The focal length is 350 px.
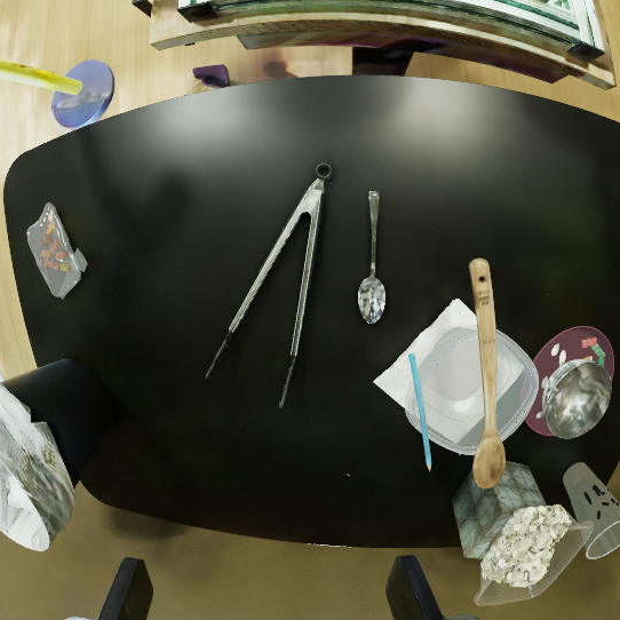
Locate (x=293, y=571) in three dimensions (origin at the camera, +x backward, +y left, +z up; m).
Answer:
(-0.537, 0.018, -0.490)

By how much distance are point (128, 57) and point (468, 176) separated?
131.1 cm

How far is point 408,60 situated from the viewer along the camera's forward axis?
1.486 ft

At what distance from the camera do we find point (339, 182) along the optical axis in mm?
420

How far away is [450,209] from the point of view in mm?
414

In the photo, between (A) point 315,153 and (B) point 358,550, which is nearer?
(A) point 315,153

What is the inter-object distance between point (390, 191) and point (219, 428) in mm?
441

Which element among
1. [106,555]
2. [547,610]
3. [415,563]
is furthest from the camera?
[106,555]

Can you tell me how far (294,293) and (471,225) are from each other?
25.0 centimetres

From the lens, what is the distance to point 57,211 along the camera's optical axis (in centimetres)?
46.1

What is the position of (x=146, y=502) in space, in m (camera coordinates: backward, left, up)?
(-0.628, 0.351, -0.418)

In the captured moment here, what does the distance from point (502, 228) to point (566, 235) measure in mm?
107

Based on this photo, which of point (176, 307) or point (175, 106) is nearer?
point (175, 106)

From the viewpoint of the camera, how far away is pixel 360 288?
44.6cm

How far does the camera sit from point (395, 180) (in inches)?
16.20

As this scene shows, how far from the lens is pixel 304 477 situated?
55.2cm

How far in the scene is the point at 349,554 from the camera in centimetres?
57.8
